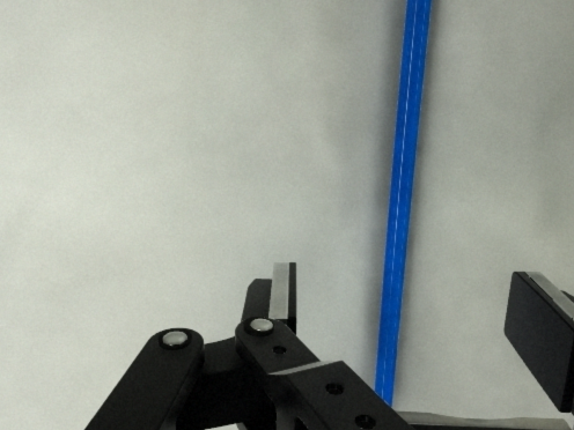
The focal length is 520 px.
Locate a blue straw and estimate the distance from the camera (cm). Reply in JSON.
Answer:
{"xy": [414, 68], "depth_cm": 18.0}

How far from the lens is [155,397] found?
0.304 feet

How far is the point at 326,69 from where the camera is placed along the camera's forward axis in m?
0.188

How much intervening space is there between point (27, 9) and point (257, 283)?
0.131 m

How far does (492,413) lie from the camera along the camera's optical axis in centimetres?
23.0

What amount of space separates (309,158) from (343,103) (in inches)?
0.93

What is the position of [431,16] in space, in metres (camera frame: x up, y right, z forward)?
(0.068, 0.049, 0.182)

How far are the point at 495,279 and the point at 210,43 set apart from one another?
0.467 feet

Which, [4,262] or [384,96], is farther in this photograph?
[4,262]

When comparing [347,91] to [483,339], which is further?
[483,339]

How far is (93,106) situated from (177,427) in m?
0.131

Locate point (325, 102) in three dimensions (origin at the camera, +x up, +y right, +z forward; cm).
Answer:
(4.1, 1.4, 19.2)

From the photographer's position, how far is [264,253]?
8.30 inches

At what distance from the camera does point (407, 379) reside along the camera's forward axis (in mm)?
227

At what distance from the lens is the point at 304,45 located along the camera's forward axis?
186 mm

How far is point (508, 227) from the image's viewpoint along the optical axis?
204mm

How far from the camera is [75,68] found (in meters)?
0.191
